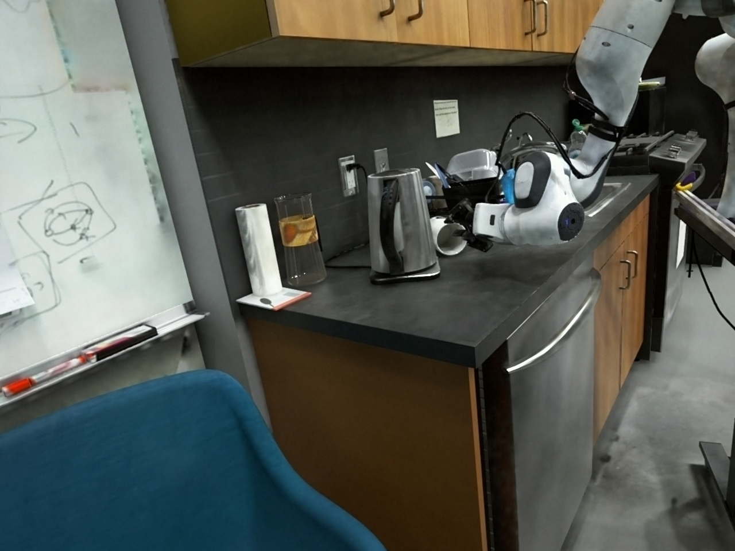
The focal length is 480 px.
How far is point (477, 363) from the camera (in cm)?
76.0
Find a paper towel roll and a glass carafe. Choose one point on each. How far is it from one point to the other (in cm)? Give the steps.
Paper towel roll: pixel (267, 284), depth ≈ 109.7 cm
Glass carafe: pixel (300, 247), depth ≈ 112.8 cm
Offset in the image plane ≈ 11.3 cm
Depth offset = 112.8 - 109.7 = 3.1 cm
Straight-line distance = √(offset in the image plane² + depth offset²) = √(11.3² + 3.1²) = 11.7 cm
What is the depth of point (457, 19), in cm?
122.0
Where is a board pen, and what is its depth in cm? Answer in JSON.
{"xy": [66, 365], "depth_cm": 94.7}
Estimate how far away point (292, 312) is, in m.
1.01
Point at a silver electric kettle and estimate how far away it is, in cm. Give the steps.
Pixel: (416, 252)
Edge pixels: (392, 169), (405, 275)
Size in the image = √((405 - 392)² + (275 - 169)²) = 107 px
Physical size ≈ 23.6 cm
Depth = focal length · physical size / size in the image = 480 · 23.6 / 107 = 105.9 cm
